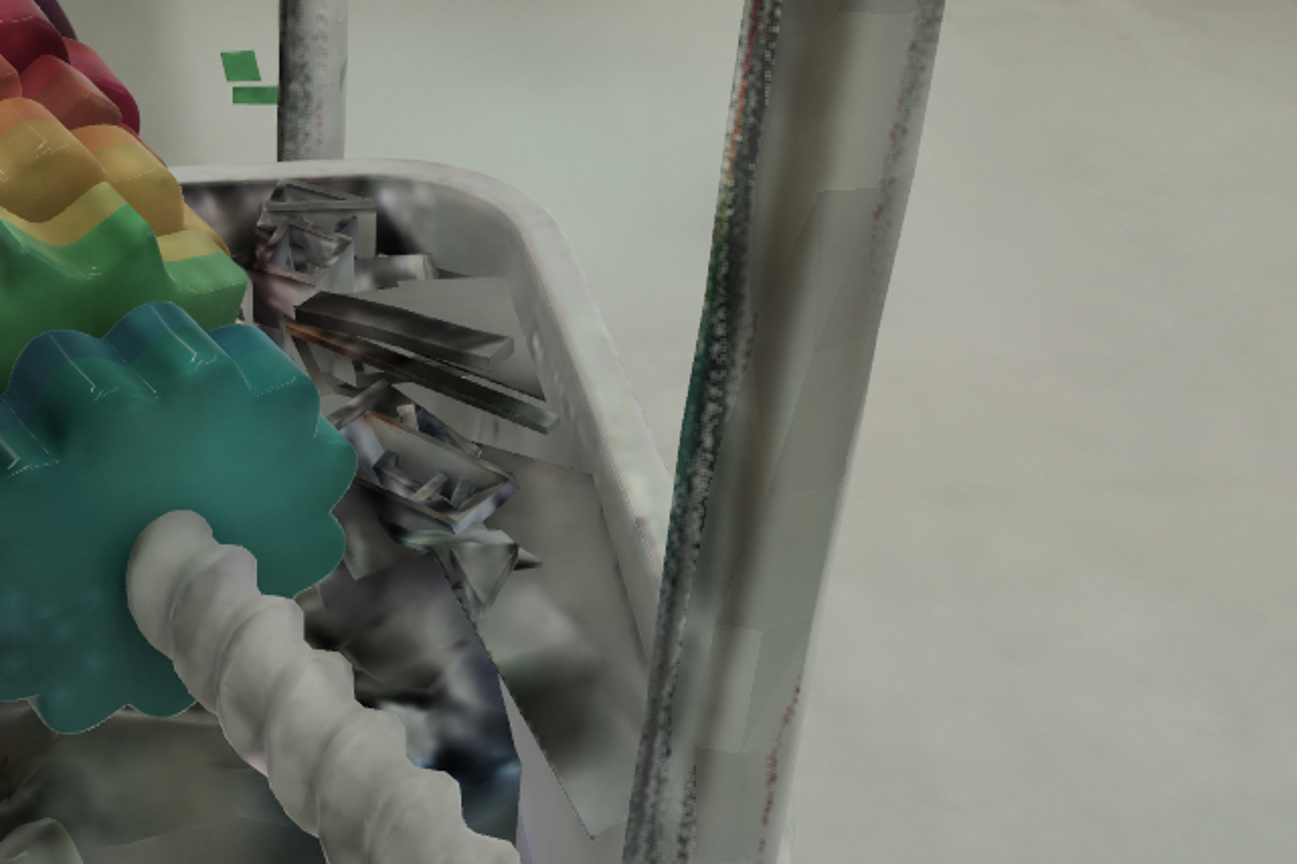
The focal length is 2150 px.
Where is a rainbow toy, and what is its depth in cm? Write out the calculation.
Location: (405, 816)
Edge pixels: (252, 766), (353, 676)
Span in pixels = sqrt((353 - 252)**2 + (766 - 676)**2) = 135 px
Physical span ~ 2.7 cm
Distance = focal length * physical span / span in pixels = 2150 * 2.7 / 135 = 43.0 cm
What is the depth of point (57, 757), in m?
0.524
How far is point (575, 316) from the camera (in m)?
0.665
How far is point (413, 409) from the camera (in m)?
0.619
